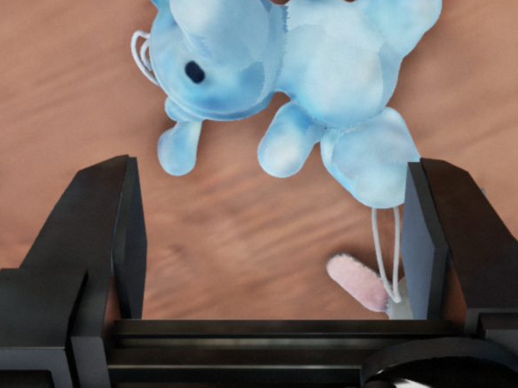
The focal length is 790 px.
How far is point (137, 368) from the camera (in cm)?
11.8
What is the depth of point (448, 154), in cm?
23.5
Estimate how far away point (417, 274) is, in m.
0.143
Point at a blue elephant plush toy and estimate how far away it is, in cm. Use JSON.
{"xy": [369, 150], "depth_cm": 19.6}
